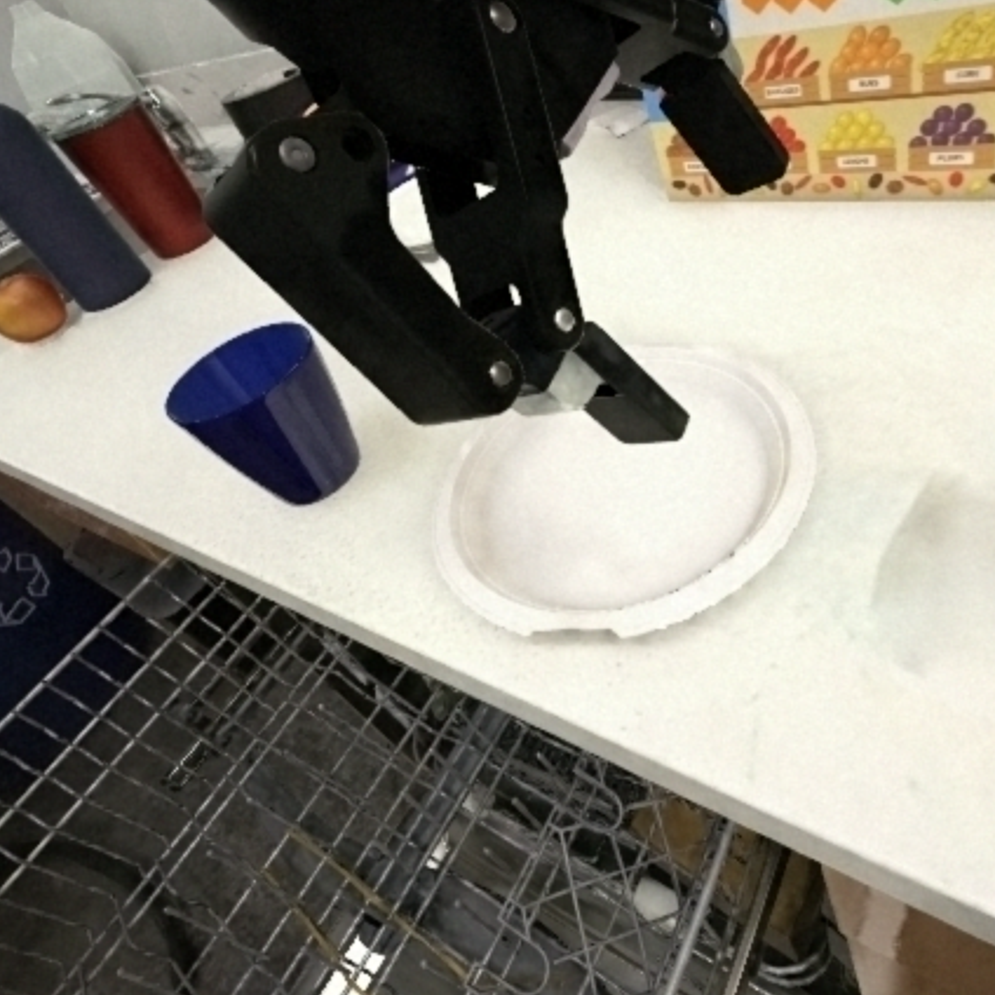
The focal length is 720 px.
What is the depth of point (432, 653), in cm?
29.9
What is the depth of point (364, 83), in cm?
12.4
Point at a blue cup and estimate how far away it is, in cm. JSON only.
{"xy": [266, 409], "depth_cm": 34.1}
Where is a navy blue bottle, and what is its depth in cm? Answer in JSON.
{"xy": [90, 273], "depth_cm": 69.1}
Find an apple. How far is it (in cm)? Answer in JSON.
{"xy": [24, 299], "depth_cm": 66.9}
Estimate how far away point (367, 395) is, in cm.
46.2
